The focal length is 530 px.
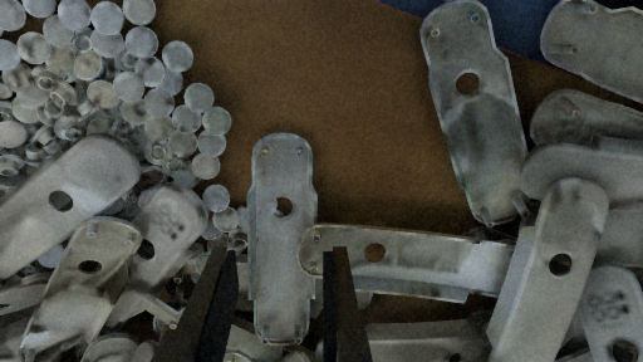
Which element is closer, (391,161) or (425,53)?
(425,53)

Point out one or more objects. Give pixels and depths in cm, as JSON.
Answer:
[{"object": "off-white plastic casing", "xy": [77, 294], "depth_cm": 22.3}]

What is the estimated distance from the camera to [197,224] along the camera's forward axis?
20.1cm

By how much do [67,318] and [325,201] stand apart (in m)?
0.122

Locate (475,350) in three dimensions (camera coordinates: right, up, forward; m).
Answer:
(0.063, -0.069, 0.217)

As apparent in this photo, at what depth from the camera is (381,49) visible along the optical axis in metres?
0.193

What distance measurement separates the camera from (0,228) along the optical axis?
7.90 inches

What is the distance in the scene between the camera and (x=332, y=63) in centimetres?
19.6

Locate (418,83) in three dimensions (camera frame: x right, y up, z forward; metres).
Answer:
(0.036, 0.036, 0.199)

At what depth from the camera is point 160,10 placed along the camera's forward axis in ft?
0.621

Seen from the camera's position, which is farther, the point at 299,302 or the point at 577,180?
the point at 299,302

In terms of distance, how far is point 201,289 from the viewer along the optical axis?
0.141 m

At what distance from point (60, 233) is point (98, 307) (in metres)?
0.046

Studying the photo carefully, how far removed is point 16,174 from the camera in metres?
0.210

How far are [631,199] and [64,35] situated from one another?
21.2 cm

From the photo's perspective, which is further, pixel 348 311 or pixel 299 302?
pixel 299 302

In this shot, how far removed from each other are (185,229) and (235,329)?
0.055 meters

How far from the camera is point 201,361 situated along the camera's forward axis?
12.2 cm
